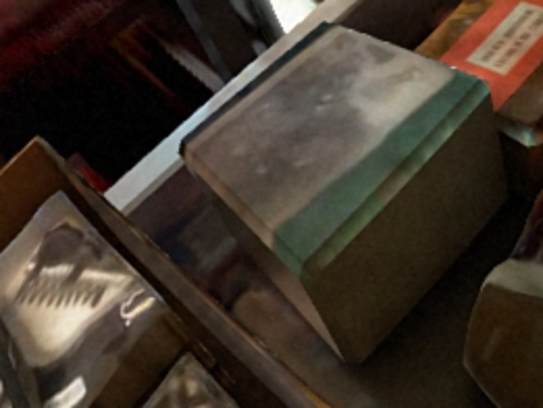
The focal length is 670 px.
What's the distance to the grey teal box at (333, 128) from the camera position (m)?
0.230 meters from the camera.
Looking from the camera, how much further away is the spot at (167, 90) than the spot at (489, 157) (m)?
Depth difference is 0.749 meters.
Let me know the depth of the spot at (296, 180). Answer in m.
Maybe 0.220 meters.
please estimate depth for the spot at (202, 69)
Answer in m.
About 1.004 meters from the camera.
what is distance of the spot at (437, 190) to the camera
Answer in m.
Estimated at 0.220 meters.
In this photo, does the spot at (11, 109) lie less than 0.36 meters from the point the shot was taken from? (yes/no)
No.
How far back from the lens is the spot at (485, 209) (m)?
It's roughly 0.247 meters from the lens.
